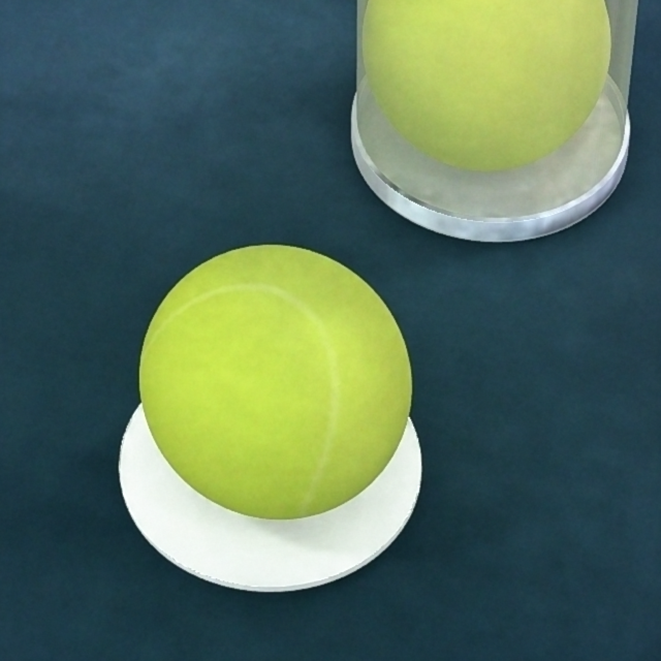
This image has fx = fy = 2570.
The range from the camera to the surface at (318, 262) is 58 centimeters.
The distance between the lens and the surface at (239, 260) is 58 centimeters.
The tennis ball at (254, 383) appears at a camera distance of 56 centimeters.
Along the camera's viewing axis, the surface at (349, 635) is 59 centimeters out.
